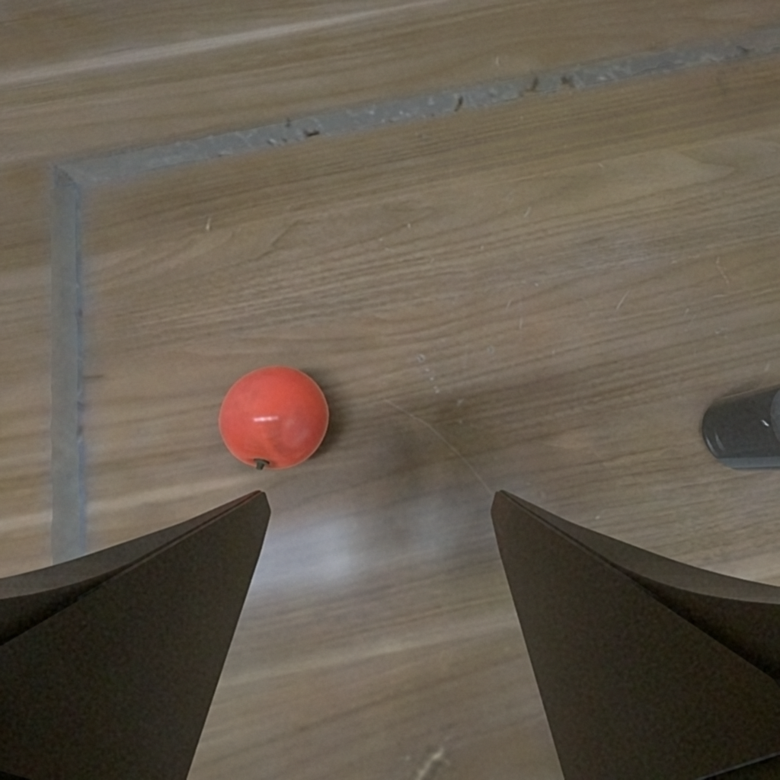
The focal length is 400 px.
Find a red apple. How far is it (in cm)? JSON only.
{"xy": [273, 398], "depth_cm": 19.8}
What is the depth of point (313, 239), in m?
0.280
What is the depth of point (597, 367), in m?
0.256
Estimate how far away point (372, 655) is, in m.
0.224
